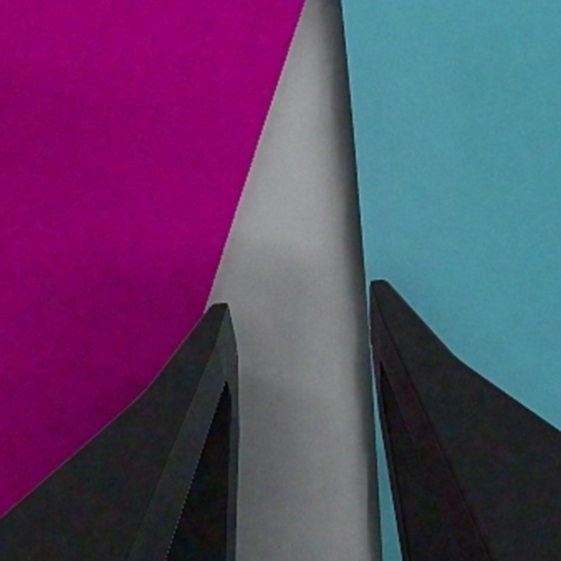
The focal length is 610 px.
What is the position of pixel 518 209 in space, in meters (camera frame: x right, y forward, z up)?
(0.057, 0.137, 0.016)

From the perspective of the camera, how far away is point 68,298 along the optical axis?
0.485 feet

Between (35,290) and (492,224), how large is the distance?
11.4cm

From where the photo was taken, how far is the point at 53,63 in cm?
15.1

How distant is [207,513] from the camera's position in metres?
0.099

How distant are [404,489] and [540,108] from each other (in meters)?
0.097

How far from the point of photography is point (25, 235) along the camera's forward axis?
0.150 metres

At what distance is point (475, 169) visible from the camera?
0.138 m

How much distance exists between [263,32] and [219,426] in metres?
0.097

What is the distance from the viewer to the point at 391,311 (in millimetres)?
95

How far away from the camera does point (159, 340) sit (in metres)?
0.145

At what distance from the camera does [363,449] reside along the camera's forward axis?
141mm

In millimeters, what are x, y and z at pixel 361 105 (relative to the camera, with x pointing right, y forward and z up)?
(19, 137, 41)

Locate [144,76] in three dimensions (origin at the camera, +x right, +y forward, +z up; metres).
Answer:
(-0.035, 0.149, 0.051)

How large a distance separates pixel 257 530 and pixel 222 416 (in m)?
0.051

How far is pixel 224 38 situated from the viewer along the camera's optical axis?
0.482ft

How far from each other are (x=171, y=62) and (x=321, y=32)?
0.130 ft
